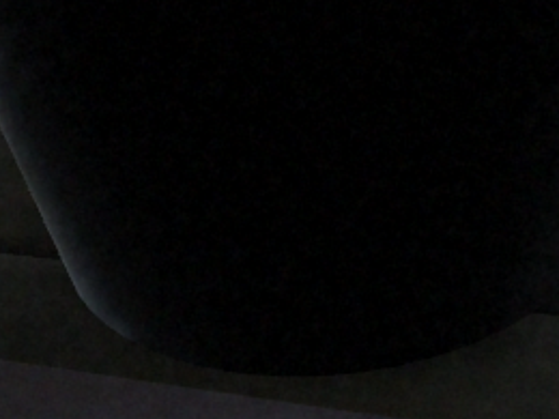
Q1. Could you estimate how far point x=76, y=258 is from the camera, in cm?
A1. 9.5

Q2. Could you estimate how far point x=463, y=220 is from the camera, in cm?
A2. 8.0

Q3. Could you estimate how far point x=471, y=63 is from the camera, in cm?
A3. 7.0

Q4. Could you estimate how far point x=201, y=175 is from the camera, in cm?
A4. 7.6

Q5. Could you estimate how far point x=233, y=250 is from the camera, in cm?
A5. 8.0

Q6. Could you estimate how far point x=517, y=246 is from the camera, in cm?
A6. 8.5

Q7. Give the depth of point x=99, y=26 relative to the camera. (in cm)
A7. 6.9

